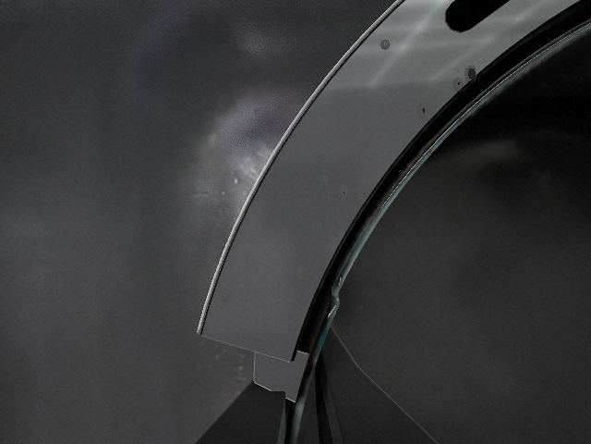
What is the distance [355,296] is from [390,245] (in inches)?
1.20

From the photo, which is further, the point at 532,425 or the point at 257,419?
the point at 532,425

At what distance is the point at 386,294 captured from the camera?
16.9cm

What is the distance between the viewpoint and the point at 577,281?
0.165 metres

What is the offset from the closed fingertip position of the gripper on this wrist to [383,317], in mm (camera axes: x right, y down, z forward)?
(41, 12, 58)

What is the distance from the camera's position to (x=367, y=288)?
16.9cm

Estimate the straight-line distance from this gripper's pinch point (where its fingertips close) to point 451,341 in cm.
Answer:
9.8

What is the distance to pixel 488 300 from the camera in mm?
167

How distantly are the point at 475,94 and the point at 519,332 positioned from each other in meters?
0.145

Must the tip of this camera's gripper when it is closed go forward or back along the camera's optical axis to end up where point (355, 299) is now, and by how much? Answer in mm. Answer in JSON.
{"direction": "forward", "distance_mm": 58}

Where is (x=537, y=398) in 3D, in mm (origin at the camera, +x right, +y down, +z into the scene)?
(122, 89, 170)

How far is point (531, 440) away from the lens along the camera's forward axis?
0.171 meters

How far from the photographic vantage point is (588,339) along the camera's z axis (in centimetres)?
16.7

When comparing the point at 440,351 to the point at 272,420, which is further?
the point at 440,351

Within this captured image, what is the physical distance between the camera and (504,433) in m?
0.171

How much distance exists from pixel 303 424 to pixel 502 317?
0.112m

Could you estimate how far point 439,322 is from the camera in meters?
0.169

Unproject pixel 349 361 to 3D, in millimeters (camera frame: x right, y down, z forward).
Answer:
(12, 31, 76)

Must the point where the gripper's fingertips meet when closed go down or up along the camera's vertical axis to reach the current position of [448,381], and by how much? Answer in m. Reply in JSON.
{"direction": "down", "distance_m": 0.044}

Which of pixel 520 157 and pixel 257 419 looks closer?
pixel 257 419

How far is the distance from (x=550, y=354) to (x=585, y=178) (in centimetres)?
8.8

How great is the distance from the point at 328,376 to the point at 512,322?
0.142m

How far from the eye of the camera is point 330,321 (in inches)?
2.50

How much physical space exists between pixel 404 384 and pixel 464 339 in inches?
1.49

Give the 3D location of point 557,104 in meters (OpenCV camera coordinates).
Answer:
(0.117, -0.052, 0.151)
